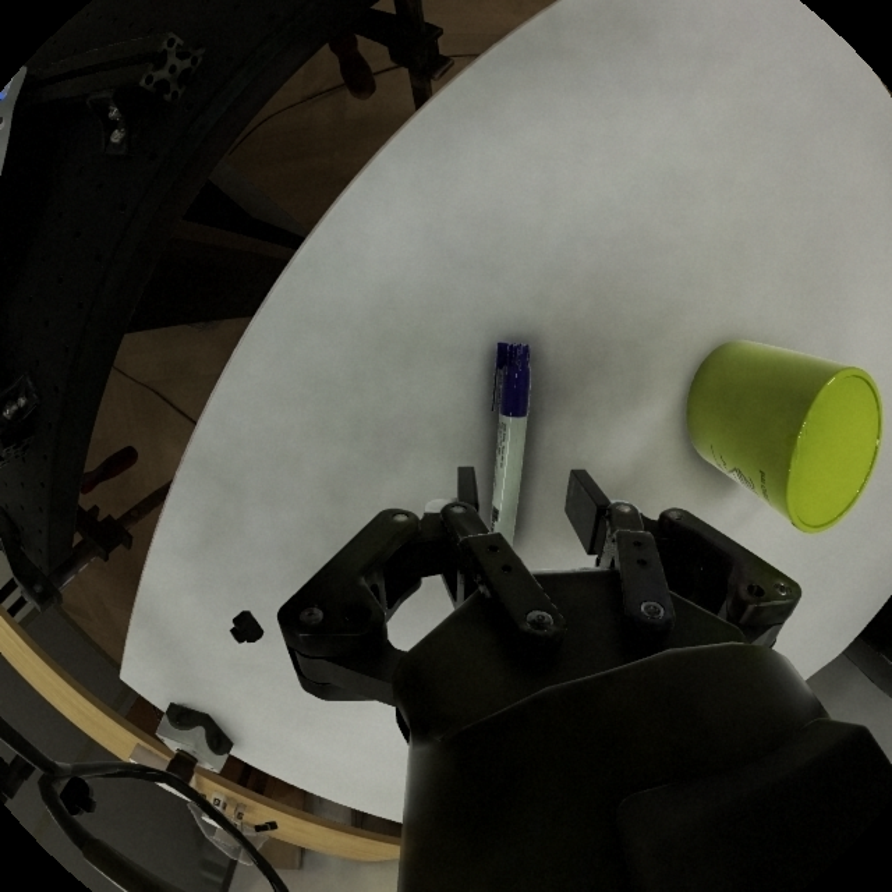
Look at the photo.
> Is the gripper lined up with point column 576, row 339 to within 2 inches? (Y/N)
N.
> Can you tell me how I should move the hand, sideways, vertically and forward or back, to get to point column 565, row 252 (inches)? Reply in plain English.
The fingertips need to go 1.1 inches right, 4.3 inches up and 2.1 inches forward.
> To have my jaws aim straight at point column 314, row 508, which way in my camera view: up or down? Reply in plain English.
Camera frame says down.
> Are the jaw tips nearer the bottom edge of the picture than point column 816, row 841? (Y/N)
N.
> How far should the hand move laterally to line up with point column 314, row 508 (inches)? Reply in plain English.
4.7 inches left, roughly.
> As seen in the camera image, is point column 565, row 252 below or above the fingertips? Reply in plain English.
In the camera image, point column 565, row 252 is above the fingertips.
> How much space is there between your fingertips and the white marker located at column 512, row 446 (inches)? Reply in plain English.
About 1.5 inches straight-line.
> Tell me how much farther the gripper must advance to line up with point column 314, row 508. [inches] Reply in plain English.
About 2.2 inches.
